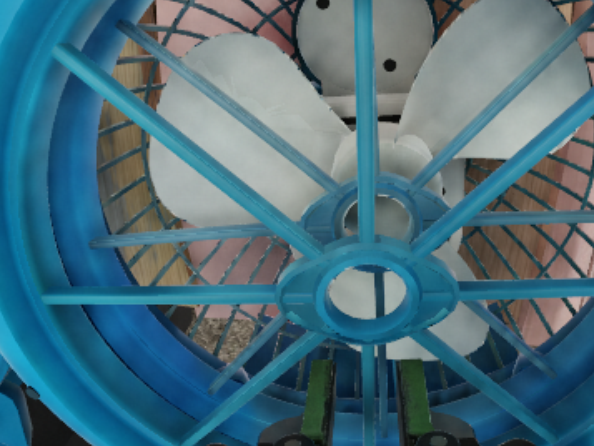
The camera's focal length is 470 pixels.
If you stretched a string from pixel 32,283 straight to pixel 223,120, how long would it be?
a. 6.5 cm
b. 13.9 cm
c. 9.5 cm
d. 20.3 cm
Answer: c
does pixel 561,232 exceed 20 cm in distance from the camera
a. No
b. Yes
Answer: b
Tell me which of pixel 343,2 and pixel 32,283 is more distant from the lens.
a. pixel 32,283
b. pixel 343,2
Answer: b
